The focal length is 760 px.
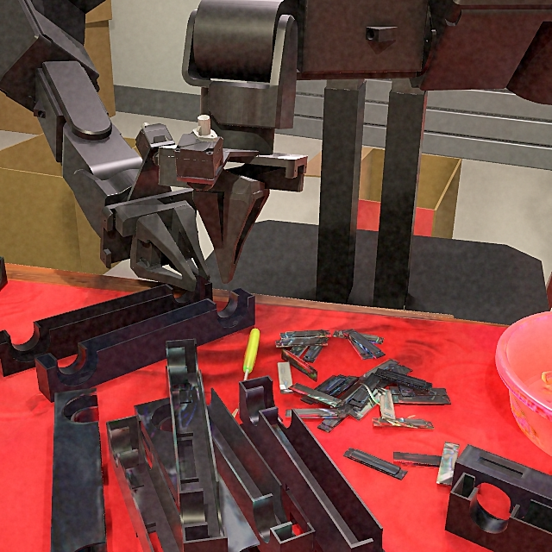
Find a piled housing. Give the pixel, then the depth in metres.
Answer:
(357, 529), 0.408 metres

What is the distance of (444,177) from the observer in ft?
6.128

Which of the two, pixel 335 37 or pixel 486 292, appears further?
pixel 486 292

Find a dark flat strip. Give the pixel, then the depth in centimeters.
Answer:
[415,401], 56.4 centimeters

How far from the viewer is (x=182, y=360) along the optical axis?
525 millimetres

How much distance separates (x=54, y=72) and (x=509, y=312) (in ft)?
2.574

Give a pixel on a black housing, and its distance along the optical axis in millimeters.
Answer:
(107, 364), 582 millimeters

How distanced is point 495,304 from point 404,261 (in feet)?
0.625

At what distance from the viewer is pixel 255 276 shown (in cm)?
133.3

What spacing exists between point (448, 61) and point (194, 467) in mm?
372

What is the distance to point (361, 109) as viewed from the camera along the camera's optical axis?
45.02 inches

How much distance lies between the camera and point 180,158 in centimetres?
47.3

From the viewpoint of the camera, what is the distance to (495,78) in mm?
631

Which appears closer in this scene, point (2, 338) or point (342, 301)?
point (2, 338)

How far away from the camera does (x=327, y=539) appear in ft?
1.302

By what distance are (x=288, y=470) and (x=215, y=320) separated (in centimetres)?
22.3

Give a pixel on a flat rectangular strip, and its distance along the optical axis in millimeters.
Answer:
(284, 388), 578 millimeters

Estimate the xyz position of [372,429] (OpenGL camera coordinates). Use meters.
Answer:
(0.068, -0.109, -0.537)

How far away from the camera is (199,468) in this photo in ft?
1.477

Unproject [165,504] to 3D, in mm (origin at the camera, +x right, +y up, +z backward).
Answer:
(-66, -136, -450)

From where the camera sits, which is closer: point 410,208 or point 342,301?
point 410,208
